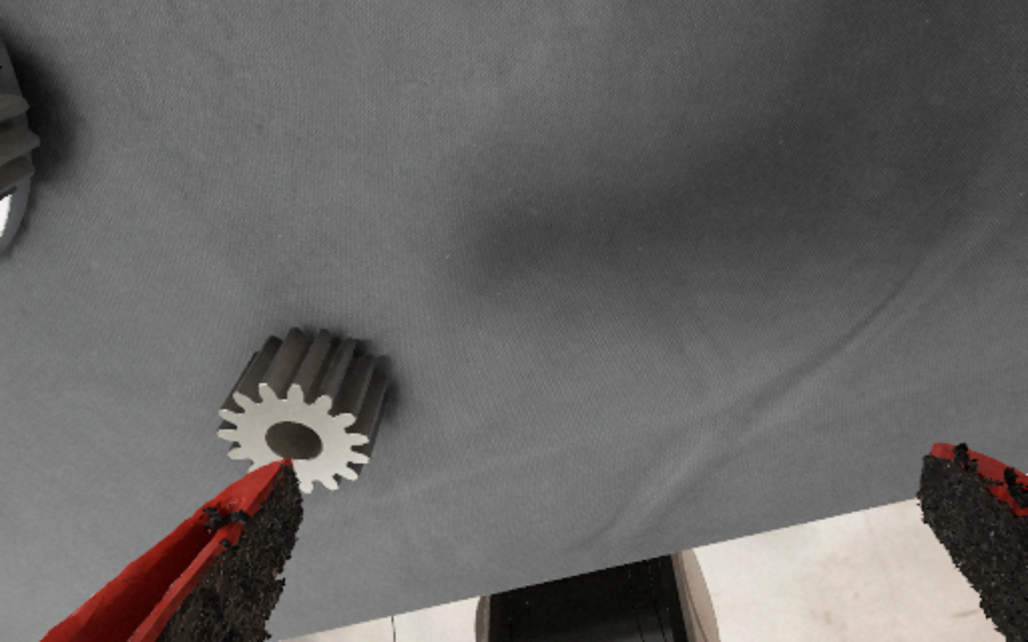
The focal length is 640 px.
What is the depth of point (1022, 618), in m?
0.08
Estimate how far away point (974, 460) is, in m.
0.09
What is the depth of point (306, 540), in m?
0.24
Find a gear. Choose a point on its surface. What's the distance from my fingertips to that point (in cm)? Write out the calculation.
Where the fingertips would meet: pixel (606, 506), depth: about 9.8 cm
Gear: pixel (300, 390), depth: about 16.3 cm
Forward = object depth - fingertip depth = 16.3 - 9.8 = 6.5 cm
Right of the fingertips: about -6.9 cm
Down from the fingertips: about -1.1 cm
Straight-line distance = sqrt(forward^2 + right^2 + down^2) = sqrt(6.5^2 + (-6.9)^2 + (-1.1)^2) = 9.5 cm
